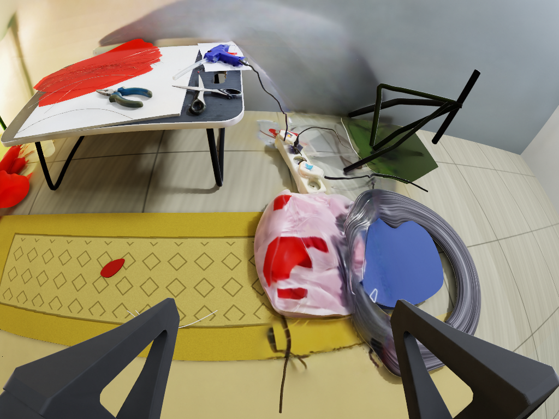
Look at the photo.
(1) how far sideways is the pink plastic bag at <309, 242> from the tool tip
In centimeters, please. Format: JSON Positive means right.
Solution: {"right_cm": 5.7}
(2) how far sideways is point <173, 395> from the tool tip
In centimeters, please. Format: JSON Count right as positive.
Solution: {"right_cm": -20.2}
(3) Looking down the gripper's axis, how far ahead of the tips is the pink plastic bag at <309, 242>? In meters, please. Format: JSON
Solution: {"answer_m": 0.375}
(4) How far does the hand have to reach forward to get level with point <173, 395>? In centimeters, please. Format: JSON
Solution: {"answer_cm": 12.0}
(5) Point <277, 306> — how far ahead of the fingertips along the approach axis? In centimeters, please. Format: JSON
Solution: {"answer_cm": 29.4}
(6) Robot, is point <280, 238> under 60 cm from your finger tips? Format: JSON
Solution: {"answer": true}
